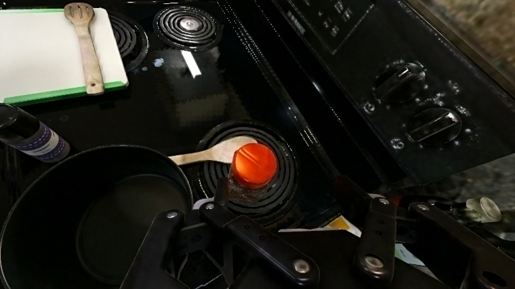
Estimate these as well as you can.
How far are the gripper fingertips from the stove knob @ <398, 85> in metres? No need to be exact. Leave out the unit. 0.22
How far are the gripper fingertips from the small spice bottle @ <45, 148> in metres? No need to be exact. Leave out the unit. 0.37
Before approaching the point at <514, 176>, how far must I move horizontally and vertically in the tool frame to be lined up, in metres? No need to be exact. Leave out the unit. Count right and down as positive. (0.36, 0.04)
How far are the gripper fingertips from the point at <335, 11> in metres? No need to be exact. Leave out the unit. 0.33
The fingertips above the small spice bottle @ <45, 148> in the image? no
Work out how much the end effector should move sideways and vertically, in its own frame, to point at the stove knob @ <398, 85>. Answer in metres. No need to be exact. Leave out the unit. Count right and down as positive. (0.18, -0.08)
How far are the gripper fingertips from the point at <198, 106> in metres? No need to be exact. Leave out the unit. 0.34
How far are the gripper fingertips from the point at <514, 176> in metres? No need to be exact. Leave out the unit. 0.37
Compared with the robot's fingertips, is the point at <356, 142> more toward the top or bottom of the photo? top
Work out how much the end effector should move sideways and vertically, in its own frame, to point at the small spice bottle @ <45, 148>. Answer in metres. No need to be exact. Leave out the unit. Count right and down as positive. (-0.33, 0.01)
